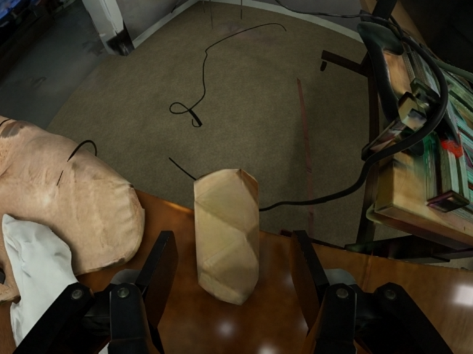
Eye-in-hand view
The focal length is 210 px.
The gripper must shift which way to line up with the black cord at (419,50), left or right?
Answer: Right, I think.
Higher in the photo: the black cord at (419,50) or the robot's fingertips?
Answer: The black cord at (419,50) is higher in the photo.
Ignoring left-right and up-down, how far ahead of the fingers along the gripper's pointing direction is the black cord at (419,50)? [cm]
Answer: 7.7cm forward.
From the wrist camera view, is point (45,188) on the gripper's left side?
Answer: Yes.
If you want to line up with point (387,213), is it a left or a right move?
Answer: Confirmed: right.
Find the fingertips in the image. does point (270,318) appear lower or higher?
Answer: In the image, point (270,318) appears lower than the fingertips.
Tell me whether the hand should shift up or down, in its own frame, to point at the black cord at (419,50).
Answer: The gripper should go up.
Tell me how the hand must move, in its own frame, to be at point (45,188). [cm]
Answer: Move 16.0cm left, 1.6cm up and 2.6cm forward.
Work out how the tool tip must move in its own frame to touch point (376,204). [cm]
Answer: Go 14.5cm right, 2.1cm down and 7.1cm forward.
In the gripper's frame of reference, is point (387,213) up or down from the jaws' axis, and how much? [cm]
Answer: It's 2.6cm down in the gripper's frame.
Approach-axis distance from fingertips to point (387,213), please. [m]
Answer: 0.059m forward.
